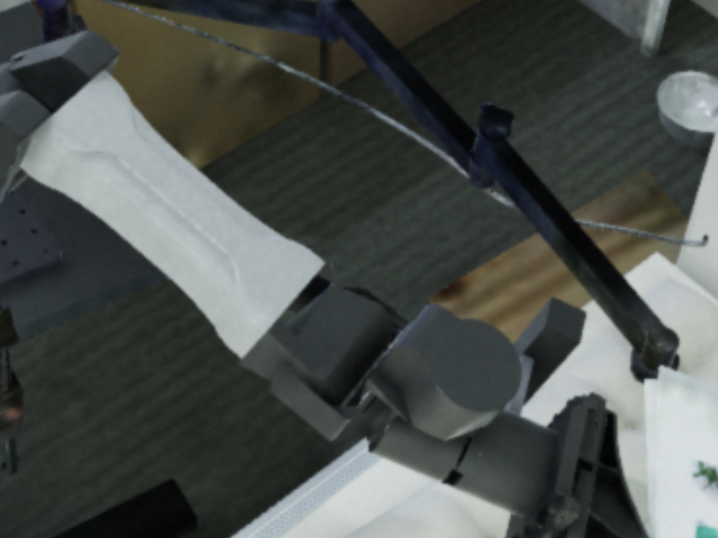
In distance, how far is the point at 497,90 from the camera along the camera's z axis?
2.50m

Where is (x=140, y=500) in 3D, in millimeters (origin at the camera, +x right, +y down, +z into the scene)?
(-269, 285, 1909)

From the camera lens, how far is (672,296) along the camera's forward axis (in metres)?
1.23

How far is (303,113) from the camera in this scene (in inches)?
96.55

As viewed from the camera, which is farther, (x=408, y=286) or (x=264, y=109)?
(x=264, y=109)

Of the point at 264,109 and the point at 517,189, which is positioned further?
the point at 264,109

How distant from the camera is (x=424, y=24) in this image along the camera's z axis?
2.56 meters

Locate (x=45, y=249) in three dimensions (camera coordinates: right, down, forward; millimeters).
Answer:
(-263, -17, 1294)

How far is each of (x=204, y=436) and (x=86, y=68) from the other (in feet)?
3.97

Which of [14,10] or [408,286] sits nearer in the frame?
[14,10]

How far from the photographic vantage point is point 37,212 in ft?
4.32

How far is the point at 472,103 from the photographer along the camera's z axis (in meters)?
2.48

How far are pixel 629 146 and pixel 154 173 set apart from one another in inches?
63.89

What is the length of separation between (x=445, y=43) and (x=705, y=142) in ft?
1.56

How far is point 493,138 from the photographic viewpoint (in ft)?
3.95

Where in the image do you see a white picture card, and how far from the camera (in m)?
(703, 463), 0.989 m

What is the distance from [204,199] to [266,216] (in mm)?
1402

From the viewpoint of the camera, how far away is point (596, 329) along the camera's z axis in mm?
1277
